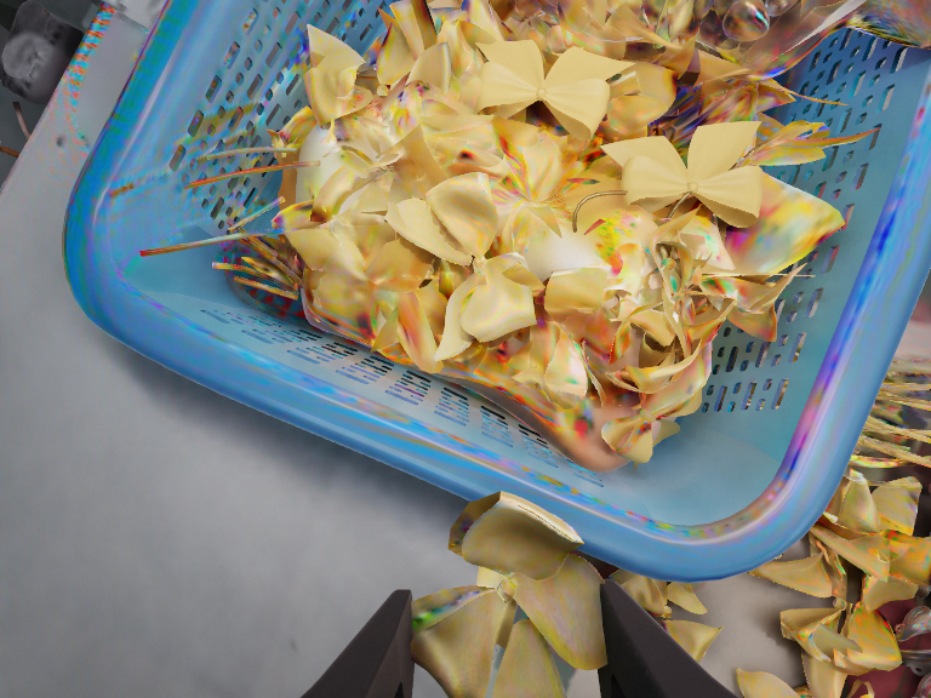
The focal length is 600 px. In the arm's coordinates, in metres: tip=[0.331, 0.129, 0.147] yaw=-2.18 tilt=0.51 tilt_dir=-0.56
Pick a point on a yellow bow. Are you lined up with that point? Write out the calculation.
Yellow bow: at (508, 75)
Spot straight below the gripper: (506, 532)
Error right in the picture ≈ 0.004 m
Error up in the picture ≈ 0.134 m
Picture right, in the arm's axes = (cos(yaw), sin(yaw)) = (cos(-2.18), sin(-2.18)) = (-0.572, -0.820)
Picture up, in the arm's axes = (-sin(yaw), cos(yaw)) = (0.820, -0.572)
Move = error right · picture right + error up · picture up = 0.004 · (-0.572, -0.820) + 0.134 · (0.820, -0.572) = (0.108, -0.080) m
Goal = tip + move = (0.331, 0.129) + (0.108, -0.080) = (0.439, 0.049) m
Distance to move = √(0.108² + (-0.080)²) = 0.134 m
Lined up (within 0.02 m)? 0.134 ≥ 0.02, so no
